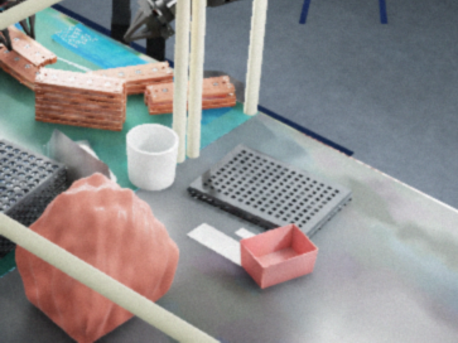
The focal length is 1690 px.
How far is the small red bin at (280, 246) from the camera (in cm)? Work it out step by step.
Real size ≈ 15.2 cm
Opposite edges: (242, 267), (314, 243)
Size in the image = √((314 − 242)² + (267 − 243)²) = 76 px
Depth = focal length × real size ÷ size in the image = 1690 × 15.2 ÷ 76 = 338.0 cm
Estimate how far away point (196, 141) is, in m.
3.680
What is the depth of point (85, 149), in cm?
356.0
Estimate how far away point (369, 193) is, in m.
3.648
